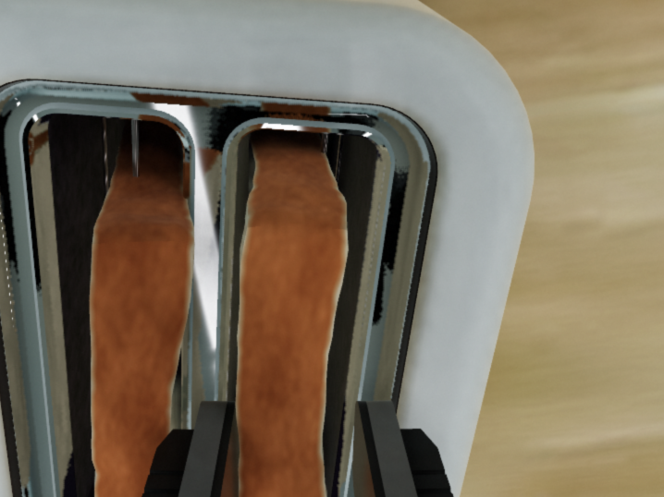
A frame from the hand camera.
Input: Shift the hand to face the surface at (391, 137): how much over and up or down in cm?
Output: Right: 1.9 cm, then up: 5.5 cm
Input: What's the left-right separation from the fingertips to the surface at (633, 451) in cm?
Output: Right: 18.9 cm
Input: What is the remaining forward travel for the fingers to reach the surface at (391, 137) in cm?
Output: 3.0 cm
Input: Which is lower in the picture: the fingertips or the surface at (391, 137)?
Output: The fingertips
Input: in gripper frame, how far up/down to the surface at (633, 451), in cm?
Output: Down: 16.6 cm
